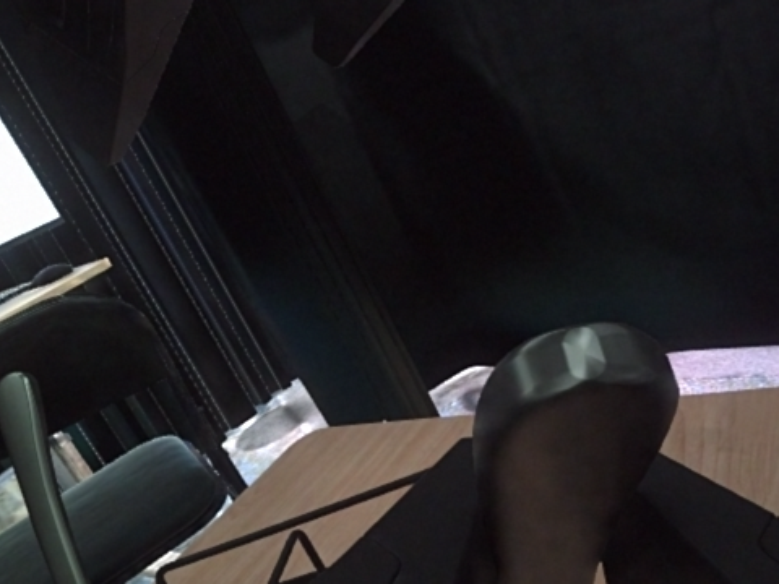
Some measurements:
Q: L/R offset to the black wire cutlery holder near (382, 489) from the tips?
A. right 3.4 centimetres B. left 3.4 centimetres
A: B.
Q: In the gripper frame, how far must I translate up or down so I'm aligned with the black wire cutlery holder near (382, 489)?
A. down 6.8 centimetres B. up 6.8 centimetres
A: A.
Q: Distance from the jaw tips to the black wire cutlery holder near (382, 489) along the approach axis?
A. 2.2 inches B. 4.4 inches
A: B.
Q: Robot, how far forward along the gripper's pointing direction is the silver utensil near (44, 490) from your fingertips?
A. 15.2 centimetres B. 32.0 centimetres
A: A.
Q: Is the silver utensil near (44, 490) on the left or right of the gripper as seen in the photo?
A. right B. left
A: B.
